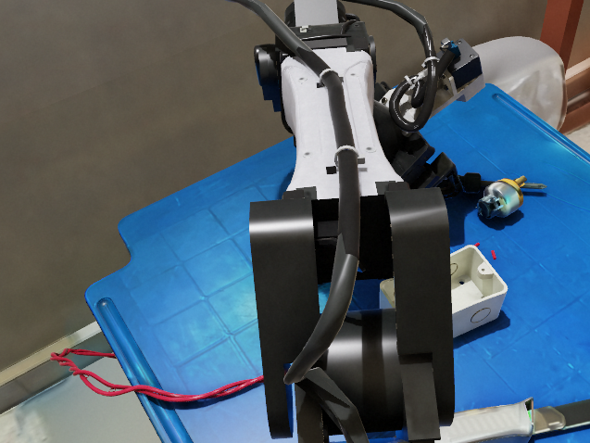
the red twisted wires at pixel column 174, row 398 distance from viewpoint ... 571 millimetres
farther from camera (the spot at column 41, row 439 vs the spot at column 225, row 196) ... the spot at column 41, row 439
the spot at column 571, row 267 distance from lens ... 639 millimetres
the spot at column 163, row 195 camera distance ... 1027 millimetres
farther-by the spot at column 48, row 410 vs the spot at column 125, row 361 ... 484 millimetres
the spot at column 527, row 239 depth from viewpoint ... 665 millimetres
